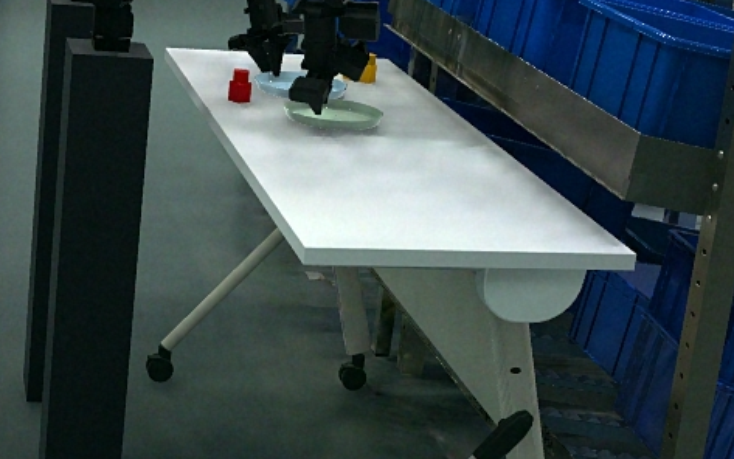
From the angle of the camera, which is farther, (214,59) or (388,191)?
(214,59)

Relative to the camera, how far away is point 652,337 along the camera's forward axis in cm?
295.9

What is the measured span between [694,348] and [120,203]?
105.2 cm

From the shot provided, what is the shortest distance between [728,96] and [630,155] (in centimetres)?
16.5

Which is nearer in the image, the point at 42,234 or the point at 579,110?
the point at 579,110

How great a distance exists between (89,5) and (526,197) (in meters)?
1.120

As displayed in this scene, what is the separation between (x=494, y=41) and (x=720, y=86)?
2.204 ft

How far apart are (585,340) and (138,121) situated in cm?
101.3

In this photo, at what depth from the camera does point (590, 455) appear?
2798 millimetres

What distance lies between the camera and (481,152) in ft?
9.796

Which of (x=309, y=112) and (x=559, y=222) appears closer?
(x=559, y=222)

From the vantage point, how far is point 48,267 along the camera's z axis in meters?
3.506

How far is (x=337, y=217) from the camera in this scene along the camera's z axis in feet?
8.189

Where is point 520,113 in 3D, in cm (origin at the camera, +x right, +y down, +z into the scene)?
(26.7, -20.1, 292.3)

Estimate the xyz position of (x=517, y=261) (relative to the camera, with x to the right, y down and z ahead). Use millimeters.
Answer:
(217, 46, 2427)

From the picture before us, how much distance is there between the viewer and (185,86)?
335.5 cm

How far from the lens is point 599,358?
3.280 metres

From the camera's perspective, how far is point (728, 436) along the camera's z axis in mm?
2723

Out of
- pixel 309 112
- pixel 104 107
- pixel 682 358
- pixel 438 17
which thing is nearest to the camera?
pixel 682 358

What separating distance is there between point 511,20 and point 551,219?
1.884ft

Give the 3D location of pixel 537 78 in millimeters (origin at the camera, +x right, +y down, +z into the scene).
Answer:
(289, -256, 2854)

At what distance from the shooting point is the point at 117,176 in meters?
2.961

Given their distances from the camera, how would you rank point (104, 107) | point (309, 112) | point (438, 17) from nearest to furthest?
point (104, 107) → point (309, 112) → point (438, 17)
